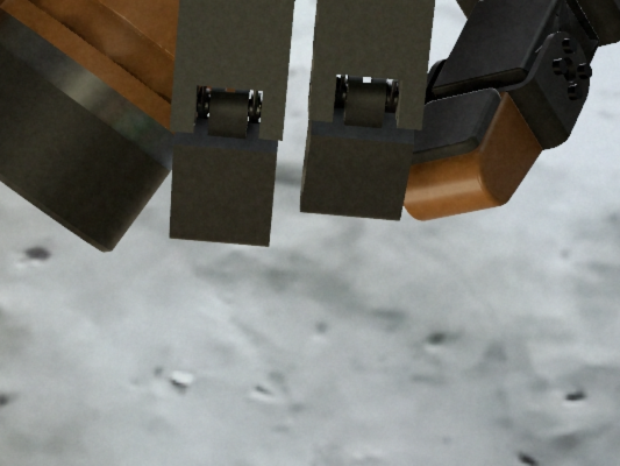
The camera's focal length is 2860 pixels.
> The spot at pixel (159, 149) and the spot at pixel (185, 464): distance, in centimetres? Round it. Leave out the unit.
98
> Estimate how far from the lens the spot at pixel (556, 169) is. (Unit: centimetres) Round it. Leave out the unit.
202
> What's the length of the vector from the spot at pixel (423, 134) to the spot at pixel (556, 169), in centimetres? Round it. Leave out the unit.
134
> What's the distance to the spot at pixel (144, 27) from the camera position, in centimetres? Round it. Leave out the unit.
91
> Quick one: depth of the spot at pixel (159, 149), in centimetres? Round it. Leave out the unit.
93
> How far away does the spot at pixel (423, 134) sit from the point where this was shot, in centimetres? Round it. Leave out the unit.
69
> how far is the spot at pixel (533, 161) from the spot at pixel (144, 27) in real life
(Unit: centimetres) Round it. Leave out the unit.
24
